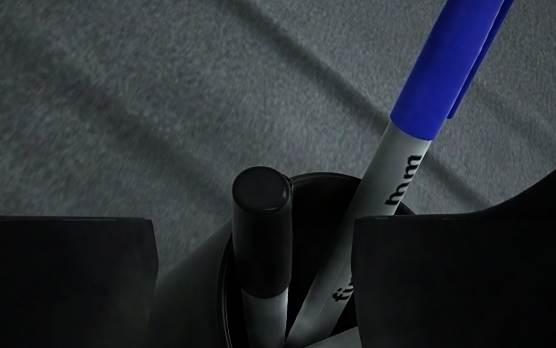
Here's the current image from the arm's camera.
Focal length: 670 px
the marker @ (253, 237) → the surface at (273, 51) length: 22.8 cm
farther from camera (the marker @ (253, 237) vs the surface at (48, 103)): the surface at (48, 103)
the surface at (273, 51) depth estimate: 34.9 cm
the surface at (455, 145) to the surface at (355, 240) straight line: 29.6 cm
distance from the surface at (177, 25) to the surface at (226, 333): 20.3 cm
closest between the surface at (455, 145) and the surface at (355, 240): the surface at (355, 240)
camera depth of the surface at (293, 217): 21.2 cm
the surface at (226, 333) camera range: 15.3 cm
